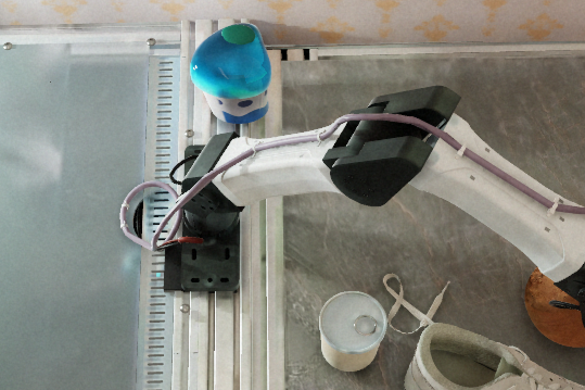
Question: Looking at the cylindrical container at (365,322), how wide is it?
Answer: 0.07m

Question: how far is the cylindrical container at (365,322) from the lace at (416,313) in real life
Answer: 0.11m

Question: What distance separates the cylindrical container at (365,322) from the camera?
Answer: 1.42m

Question: What depth would a depth sensor at the camera report for the lace at (416,313)?
Answer: 1.51m

